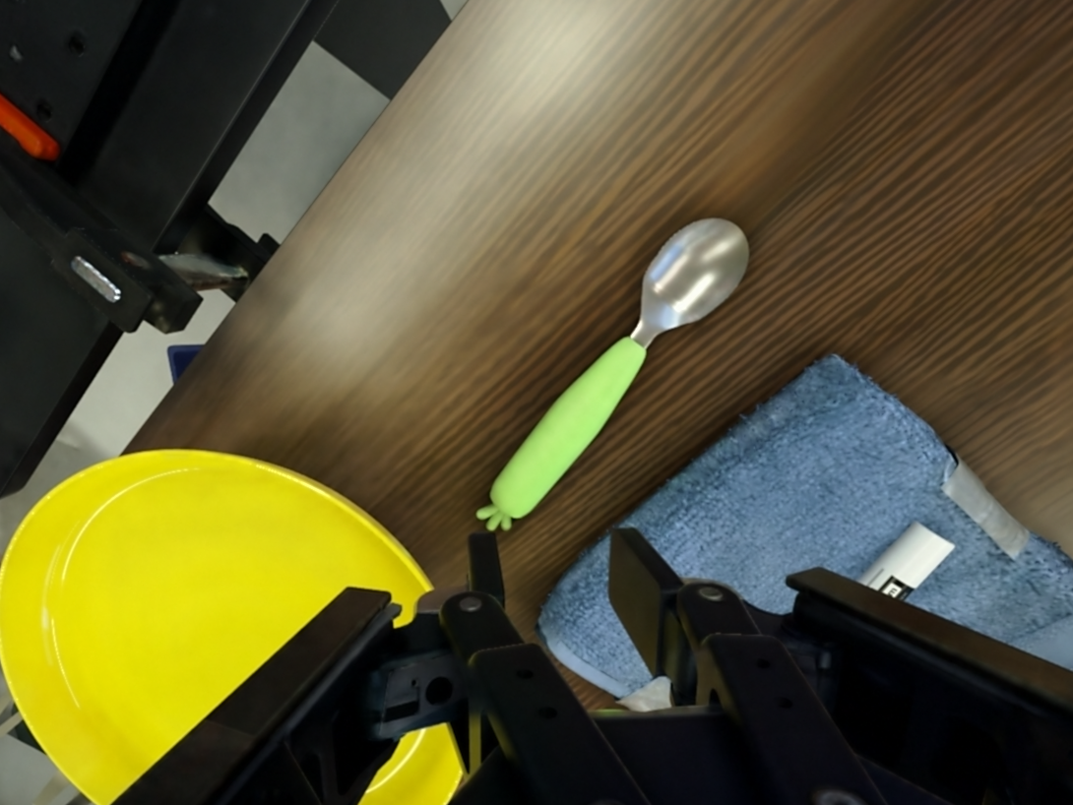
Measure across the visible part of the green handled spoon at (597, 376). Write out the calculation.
True size ≈ 13.8 cm
Edge pixels: (490, 493), (737, 226)
Size in the image = √((737 − 490)² + (493 − 226)²) = 364 px
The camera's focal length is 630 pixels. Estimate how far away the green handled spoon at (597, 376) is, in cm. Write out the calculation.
Distance from the camera = focal length × true size / size in the image = 630 × 13.8 / 364 = 23.9 cm
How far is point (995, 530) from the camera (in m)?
0.232
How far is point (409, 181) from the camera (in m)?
0.249
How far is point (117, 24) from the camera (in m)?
0.204
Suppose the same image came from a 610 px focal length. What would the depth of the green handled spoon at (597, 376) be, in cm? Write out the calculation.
Distance from the camera = focal length × true size / size in the image = 610 × 13.8 / 364 = 23.1 cm
